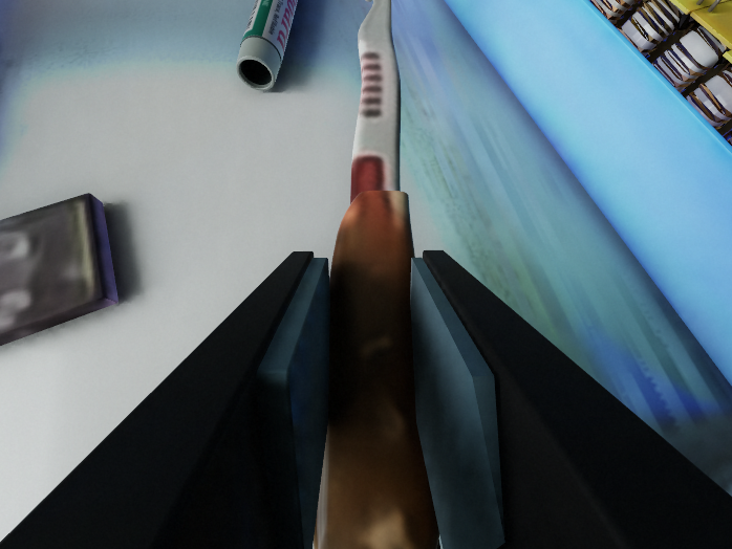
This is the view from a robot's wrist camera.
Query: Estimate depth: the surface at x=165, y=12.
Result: about 158 millimetres
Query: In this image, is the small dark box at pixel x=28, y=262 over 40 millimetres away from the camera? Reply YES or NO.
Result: YES
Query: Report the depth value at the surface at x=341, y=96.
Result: about 139 millimetres
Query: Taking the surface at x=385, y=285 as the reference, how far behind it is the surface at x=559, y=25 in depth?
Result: about 37 millimetres
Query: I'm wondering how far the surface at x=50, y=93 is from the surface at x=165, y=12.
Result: about 64 millimetres
